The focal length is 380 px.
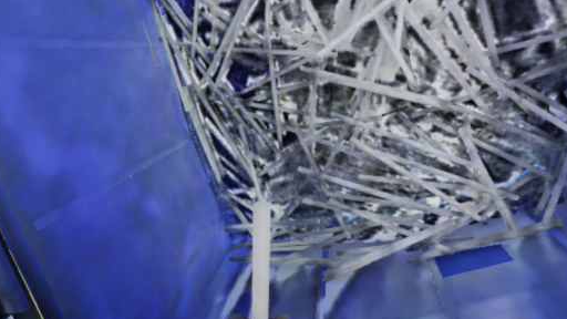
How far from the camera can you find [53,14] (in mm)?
256

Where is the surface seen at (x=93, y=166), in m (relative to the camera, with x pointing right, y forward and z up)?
(-0.140, 0.256, -0.006)

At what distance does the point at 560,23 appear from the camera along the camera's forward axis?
0.292 metres

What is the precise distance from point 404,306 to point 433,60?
0.602 ft

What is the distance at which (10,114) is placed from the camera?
20.1cm

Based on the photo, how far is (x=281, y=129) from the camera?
0.371m

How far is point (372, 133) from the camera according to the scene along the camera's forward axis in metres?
0.329

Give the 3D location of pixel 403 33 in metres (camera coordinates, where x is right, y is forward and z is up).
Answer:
(0.094, 0.329, 0.102)

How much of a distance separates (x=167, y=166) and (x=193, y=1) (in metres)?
0.171

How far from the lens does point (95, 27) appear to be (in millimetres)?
300

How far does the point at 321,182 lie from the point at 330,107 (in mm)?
68

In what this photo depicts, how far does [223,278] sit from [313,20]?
264 mm

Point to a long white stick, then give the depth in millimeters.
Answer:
(258,264), 84 millimeters

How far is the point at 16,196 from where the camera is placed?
19.1cm

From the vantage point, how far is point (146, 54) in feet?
1.204
